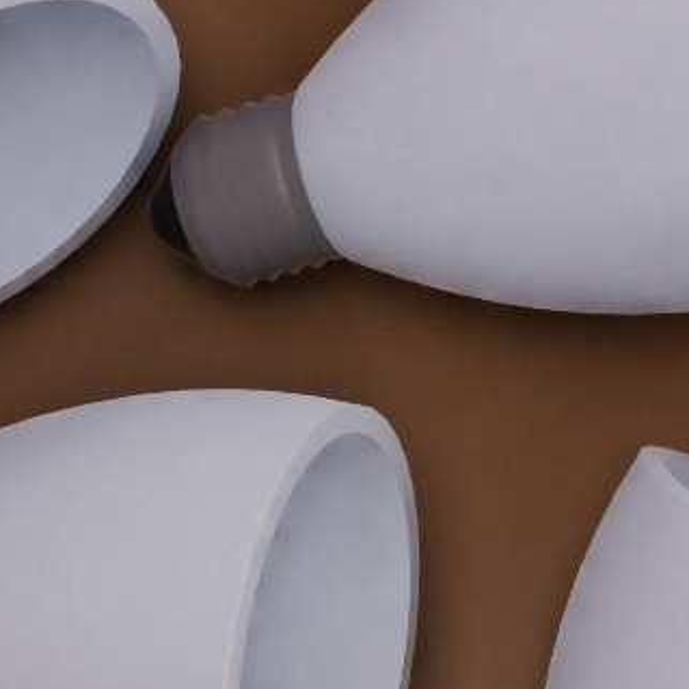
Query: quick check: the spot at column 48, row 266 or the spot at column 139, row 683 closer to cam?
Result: The spot at column 139, row 683
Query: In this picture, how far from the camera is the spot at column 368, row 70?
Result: 20.4 inches
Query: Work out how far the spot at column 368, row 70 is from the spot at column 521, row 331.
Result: 2.3 inches
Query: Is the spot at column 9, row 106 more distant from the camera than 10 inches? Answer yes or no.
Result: Yes
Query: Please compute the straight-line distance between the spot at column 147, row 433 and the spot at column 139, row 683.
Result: 1.4 inches
